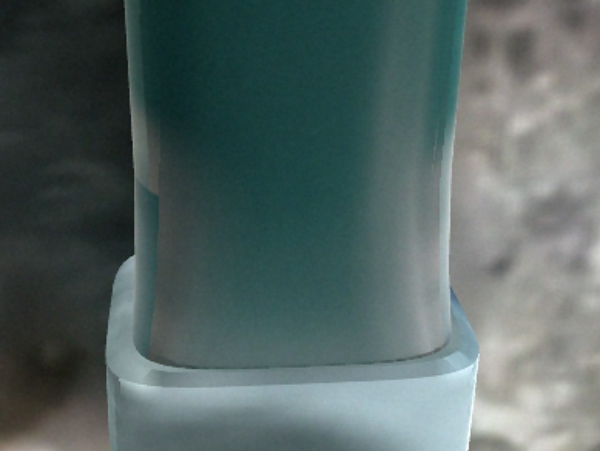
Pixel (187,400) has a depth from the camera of 16.4 cm.
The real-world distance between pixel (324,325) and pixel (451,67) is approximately 4.4 cm.
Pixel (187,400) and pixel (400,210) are 4.6 cm apart.
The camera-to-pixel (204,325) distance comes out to 16.0 cm.
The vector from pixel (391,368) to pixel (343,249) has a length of 2.4 cm.
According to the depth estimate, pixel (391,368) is 16.6 cm from the camera.
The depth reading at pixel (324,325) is 16.1 cm.
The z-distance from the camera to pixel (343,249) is 15.4 cm.
